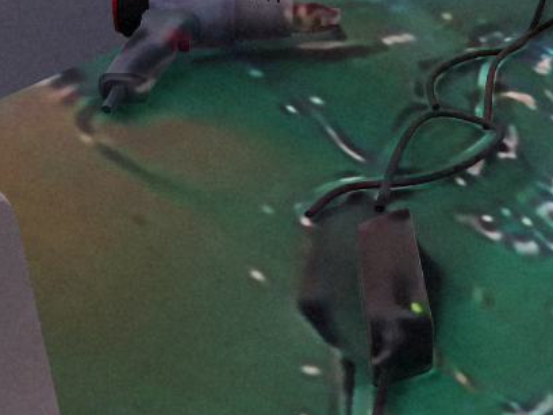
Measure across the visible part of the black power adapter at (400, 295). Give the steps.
True span ≈ 4.0 cm
Edge pixels: (361, 300), (427, 292)
Span in the image = √((427 - 361)² + (300 - 292)²) = 66 px
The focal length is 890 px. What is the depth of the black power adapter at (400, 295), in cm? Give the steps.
Depth = focal length × true span / span in the image = 890 × 4.0 / 66 = 53.9 cm
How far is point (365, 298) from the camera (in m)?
0.530
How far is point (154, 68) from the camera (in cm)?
88.9
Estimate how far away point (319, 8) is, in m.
1.014
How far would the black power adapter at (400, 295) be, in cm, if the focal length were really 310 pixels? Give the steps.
Depth = focal length × true span / span in the image = 310 × 4.0 / 66 = 18.8 cm
